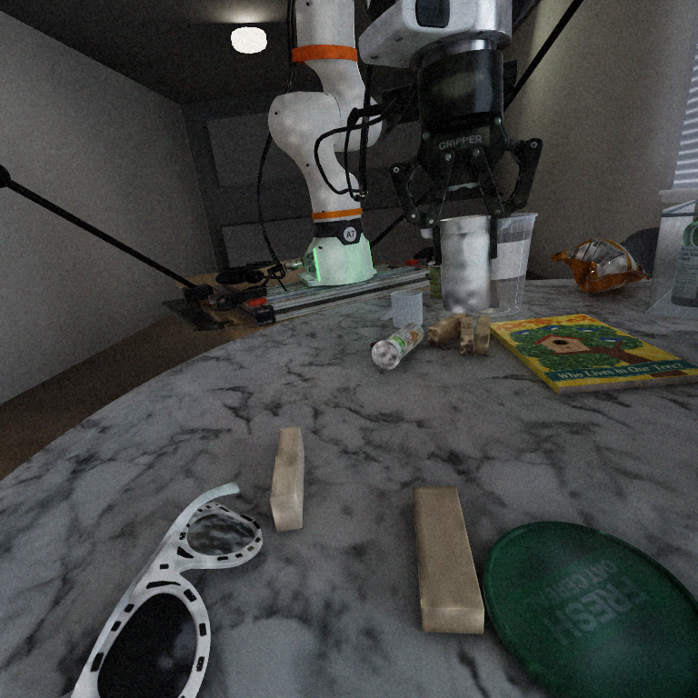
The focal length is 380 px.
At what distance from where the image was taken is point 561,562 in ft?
0.60

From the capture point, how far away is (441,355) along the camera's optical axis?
1.475 ft

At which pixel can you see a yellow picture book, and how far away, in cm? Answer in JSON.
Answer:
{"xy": [579, 344], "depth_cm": 41.4}

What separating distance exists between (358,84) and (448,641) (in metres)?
0.88

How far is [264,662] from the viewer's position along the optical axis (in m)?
0.16

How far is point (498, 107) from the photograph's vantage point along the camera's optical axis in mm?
328

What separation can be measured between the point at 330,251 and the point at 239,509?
68.8cm

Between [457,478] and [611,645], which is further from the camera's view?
[457,478]

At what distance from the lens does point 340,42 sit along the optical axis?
0.70 metres

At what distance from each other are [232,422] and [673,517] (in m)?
0.32

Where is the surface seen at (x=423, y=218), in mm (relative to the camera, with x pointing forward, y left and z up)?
(386, -75, 133)

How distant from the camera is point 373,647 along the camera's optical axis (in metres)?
0.16

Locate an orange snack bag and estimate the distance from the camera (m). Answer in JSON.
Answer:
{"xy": [589, 264], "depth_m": 0.630}

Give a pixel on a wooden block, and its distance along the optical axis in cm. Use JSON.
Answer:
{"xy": [441, 581], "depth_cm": 16.8}

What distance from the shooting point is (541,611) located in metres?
0.16

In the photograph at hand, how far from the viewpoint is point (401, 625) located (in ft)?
0.55

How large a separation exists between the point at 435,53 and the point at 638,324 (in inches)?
15.52

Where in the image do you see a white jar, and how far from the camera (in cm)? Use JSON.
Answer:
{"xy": [458, 253], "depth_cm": 37.5}

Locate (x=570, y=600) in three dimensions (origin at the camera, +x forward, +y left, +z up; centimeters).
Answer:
(16.5, -9.6, -10.9)

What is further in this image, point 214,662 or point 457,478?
point 457,478

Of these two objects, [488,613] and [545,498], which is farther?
[545,498]
